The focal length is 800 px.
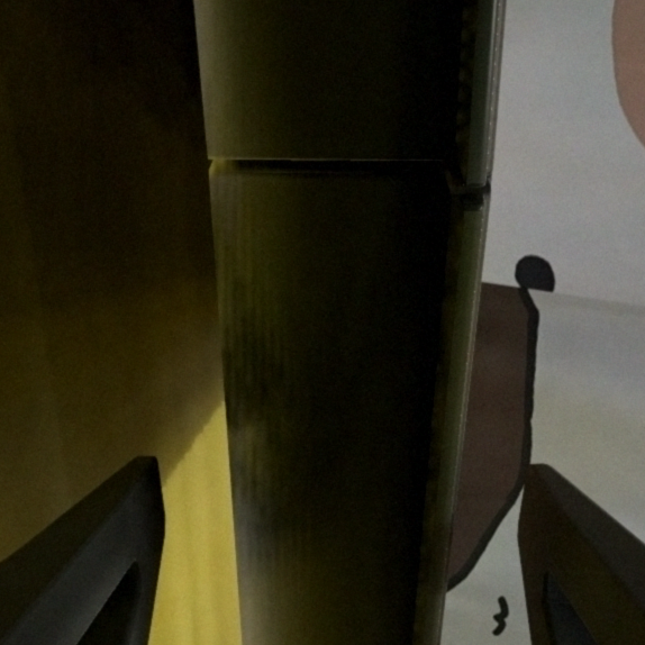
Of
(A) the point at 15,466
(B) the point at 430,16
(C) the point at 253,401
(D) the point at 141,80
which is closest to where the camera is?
(B) the point at 430,16

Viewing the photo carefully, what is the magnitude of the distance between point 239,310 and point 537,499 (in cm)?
5.0

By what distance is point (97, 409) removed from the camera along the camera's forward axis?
0.236m

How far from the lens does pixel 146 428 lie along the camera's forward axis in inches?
10.57

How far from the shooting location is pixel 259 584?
0.342ft

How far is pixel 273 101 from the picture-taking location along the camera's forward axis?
0.073 metres

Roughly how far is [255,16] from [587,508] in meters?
0.067

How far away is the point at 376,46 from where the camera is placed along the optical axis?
0.230 ft

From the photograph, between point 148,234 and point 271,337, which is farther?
point 148,234

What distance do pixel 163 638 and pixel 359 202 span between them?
27.4cm

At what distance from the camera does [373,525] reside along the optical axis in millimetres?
98

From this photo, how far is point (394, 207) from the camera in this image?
0.077 meters

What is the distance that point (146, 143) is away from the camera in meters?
0.241

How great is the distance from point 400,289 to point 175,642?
28.0 centimetres

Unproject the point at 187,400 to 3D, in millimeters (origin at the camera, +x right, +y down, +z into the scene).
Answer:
(-50, 29, 297)

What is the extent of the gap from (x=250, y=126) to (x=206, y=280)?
227 millimetres

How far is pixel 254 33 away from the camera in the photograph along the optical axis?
0.070 meters

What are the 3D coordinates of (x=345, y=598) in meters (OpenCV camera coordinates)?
(0.003, 0.036, 0.105)

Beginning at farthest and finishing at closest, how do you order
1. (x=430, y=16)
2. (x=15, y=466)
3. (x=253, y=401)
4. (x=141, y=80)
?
(x=141, y=80), (x=15, y=466), (x=253, y=401), (x=430, y=16)

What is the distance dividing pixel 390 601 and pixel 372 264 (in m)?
0.049

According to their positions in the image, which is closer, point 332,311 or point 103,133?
point 332,311

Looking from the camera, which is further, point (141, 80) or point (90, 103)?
point (141, 80)

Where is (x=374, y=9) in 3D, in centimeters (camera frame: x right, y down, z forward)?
(0.5, -2.7, 6.8)
